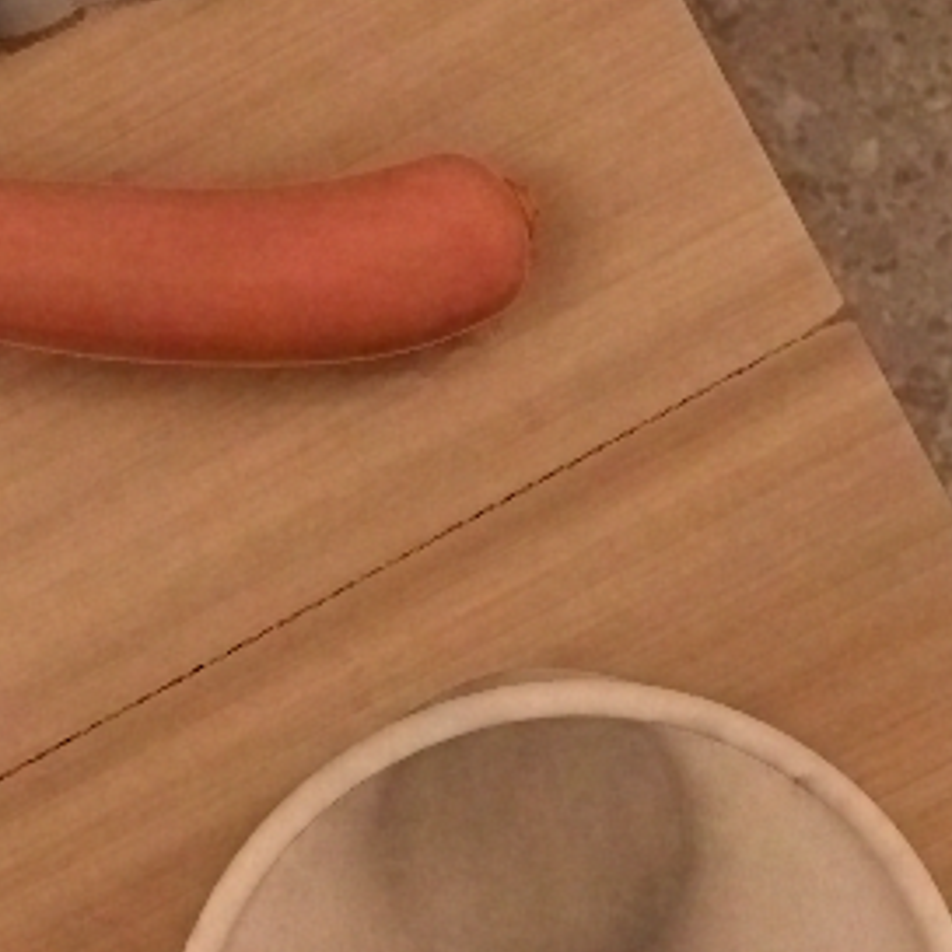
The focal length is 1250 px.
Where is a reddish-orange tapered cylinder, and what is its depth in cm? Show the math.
Location: (320, 285)
Opposite edges: (113, 359), (117, 185)
Apparent size = √((117 − 113)² + (359 − 185)²) = 174 px
Real size ≈ 2.9 cm
Depth = focal length × real size / apparent size = 1250 × 2.9 / 174 = 20.8 cm
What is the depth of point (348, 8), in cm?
22.9
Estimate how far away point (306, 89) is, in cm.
23.0
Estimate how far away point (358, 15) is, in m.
0.23
